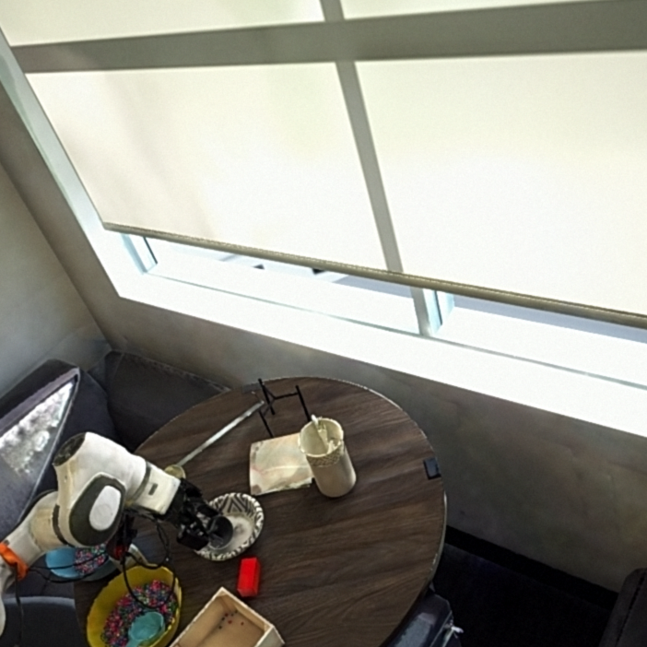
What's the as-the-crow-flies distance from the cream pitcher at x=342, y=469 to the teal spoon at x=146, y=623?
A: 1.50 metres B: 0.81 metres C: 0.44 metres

C

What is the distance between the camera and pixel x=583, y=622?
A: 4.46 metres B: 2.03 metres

B

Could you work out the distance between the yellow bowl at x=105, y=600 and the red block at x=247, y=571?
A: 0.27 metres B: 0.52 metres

A

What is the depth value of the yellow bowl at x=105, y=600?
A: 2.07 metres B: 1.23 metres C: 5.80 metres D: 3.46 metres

B

